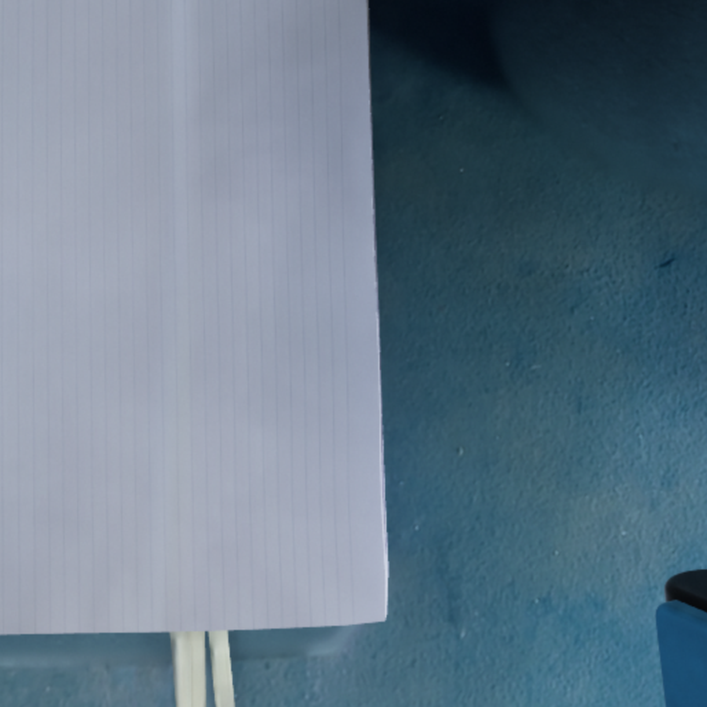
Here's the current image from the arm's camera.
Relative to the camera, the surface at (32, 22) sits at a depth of 45.8 centimetres.
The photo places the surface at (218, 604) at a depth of 45.2 centimetres.
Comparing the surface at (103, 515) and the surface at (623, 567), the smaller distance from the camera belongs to the surface at (103, 515).
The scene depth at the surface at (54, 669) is 53.6 centimetres.
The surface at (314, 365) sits 45.9 centimetres from the camera.
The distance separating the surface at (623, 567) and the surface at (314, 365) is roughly 25.2 centimetres.
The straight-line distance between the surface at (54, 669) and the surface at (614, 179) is 47.8 centimetres.
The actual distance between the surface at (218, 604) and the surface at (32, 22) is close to 33.3 centimetres.
